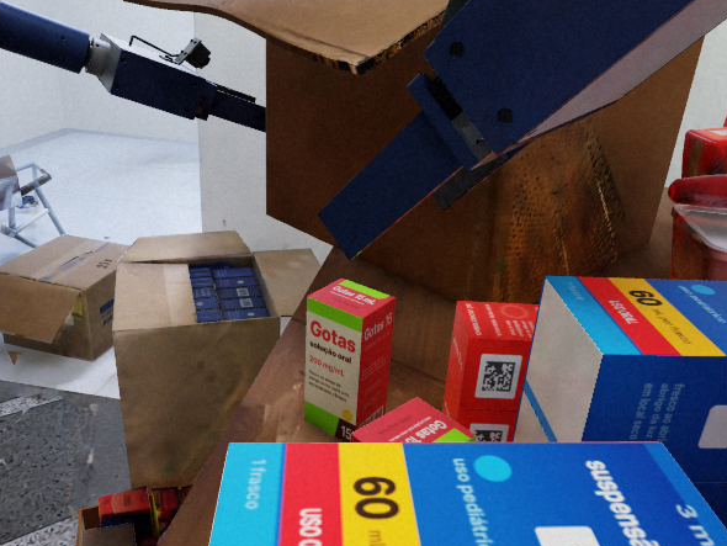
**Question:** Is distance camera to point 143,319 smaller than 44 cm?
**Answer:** nope

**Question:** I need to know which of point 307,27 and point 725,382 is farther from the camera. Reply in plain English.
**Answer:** Point 307,27 is the more distant one.

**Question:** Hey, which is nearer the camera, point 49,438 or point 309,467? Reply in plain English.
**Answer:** The nearer one is point 309,467.

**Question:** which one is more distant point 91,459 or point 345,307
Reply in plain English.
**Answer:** That would be point 91,459.

